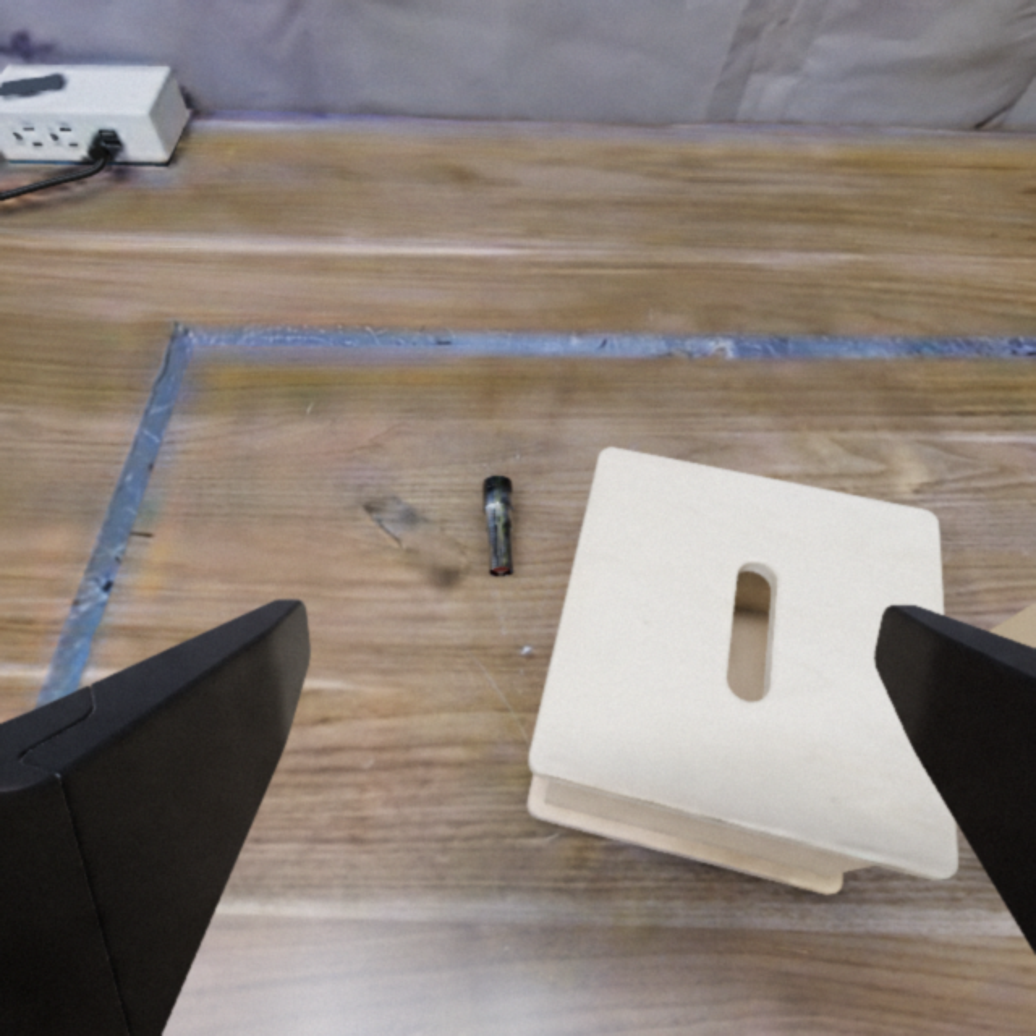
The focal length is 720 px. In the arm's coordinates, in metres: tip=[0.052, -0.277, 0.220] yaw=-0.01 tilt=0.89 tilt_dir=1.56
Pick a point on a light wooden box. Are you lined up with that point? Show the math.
Light wooden box: pixel (690, 646)
Going straight down, the gripper lands at: (538, 843)
Offset right in the picture ≈ 0.056 m
Offset up in the picture ≈ 0.060 m
Picture right, in the arm's axes = (cos(yaw), sin(yaw)) = (cos(-0.01), sin(-0.01)) = (1.000, -0.010)
Picture up, in the arm's axes = (-sin(yaw), cos(yaw)) = (0.010, 1.000)
Move = offset right * picture right + offset up * picture up = 0.056 * (1.000, -0.010) + 0.060 * (0.010, 1.000) = (0.057, 0.059) m
Target = tip + move = (0.052, -0.277) + (0.057, 0.059) = (0.109, -0.218) m
Distance to move = sqrt(0.057^2 + 0.059^2) = 0.082 m
Lined up (within 0.02 m)? 0.082 >= 0.02, so no
